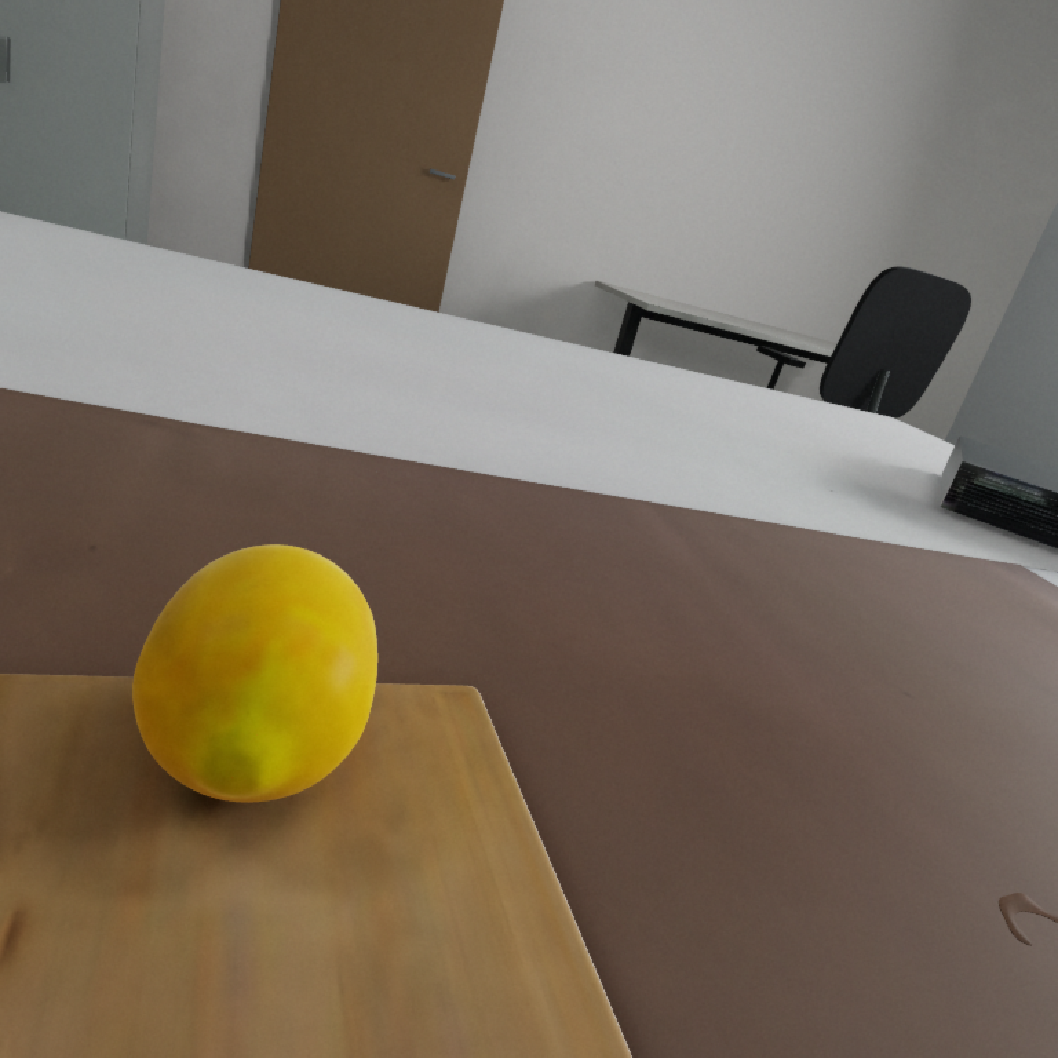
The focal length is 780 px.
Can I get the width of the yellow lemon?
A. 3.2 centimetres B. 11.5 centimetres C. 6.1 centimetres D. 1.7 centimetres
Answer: C.
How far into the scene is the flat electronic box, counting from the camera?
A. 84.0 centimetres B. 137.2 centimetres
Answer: A.
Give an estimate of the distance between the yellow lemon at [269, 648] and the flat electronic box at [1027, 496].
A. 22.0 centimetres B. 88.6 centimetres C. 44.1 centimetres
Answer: B.
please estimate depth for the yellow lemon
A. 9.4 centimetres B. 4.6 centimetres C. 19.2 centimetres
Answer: C.
